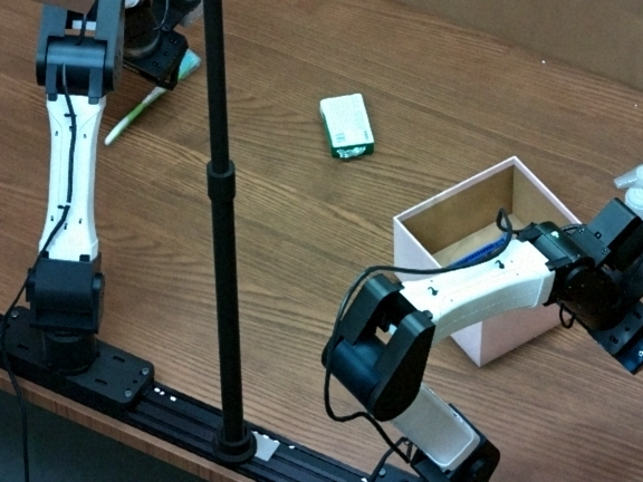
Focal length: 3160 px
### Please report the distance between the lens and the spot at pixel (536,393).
Approximately 378 cm.

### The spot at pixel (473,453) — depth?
Maybe 349 cm.

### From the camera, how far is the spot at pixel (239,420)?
It's about 365 cm away.

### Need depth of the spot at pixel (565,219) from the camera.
That's 385 cm.

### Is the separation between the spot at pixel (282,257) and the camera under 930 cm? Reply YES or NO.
YES.

